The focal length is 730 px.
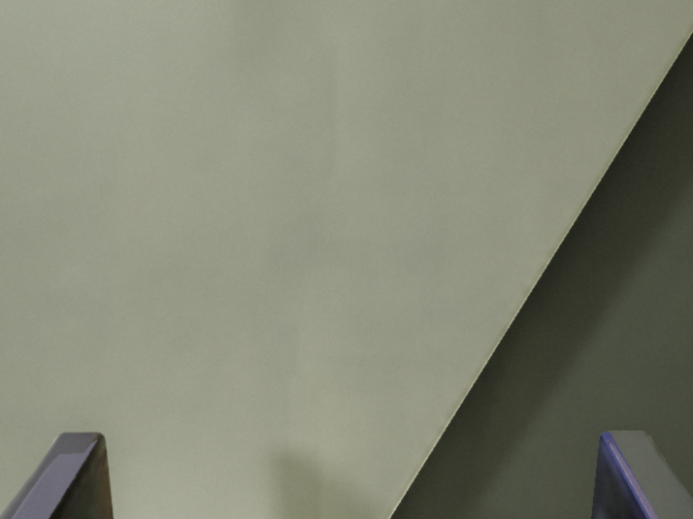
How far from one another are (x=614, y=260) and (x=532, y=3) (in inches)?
2.85

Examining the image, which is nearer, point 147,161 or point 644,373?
point 147,161

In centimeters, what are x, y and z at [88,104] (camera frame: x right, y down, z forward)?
(-4.8, -2.9, 13.8)

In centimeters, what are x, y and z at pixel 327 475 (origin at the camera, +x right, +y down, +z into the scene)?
(-0.4, 4.8, 16.1)

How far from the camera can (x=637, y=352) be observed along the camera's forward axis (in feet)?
0.596

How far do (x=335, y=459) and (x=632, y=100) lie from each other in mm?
95

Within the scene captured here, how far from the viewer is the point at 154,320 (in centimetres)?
15.1

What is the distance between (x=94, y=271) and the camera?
0.149 metres

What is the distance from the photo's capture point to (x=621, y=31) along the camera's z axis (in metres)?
0.128

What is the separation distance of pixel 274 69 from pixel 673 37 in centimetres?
7.1

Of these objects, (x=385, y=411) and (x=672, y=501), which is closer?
(x=672, y=501)

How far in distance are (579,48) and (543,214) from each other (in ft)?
0.102

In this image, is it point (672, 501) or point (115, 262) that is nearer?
point (672, 501)

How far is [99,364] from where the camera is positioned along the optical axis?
15.6 cm

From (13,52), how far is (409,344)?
9.4 centimetres

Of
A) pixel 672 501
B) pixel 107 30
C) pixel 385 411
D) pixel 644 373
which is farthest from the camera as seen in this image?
pixel 644 373

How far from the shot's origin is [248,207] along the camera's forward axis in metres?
0.142

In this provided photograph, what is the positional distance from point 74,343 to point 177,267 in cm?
2.9

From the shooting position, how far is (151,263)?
5.80 inches

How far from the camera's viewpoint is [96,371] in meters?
0.156

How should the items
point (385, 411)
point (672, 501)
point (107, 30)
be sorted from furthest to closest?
point (385, 411) > point (107, 30) > point (672, 501)

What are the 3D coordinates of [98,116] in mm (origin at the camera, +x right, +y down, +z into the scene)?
(-47, -27, 138)

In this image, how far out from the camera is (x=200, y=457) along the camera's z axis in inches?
6.37
